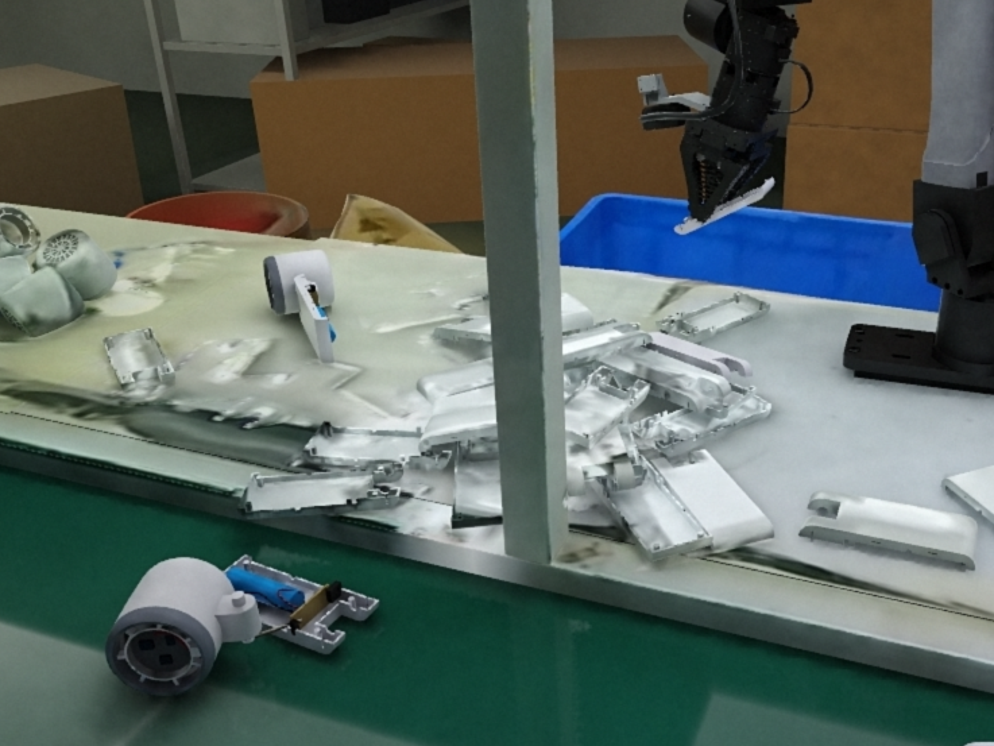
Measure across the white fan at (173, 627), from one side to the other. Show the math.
True size ≈ 5.7 cm
Edge pixels: (132, 595), (214, 660)
Size in the image = √((214 − 132)² + (660 − 595)²) = 105 px
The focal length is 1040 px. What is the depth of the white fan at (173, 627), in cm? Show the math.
Depth = focal length × true size ÷ size in the image = 1040 × 5.7 ÷ 105 = 56.5 cm
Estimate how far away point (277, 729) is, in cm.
53.6
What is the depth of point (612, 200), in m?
1.401
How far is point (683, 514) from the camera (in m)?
0.662
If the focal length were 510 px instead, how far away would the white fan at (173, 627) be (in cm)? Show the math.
Depth = focal length × true size ÷ size in the image = 510 × 5.7 ÷ 105 = 27.7 cm
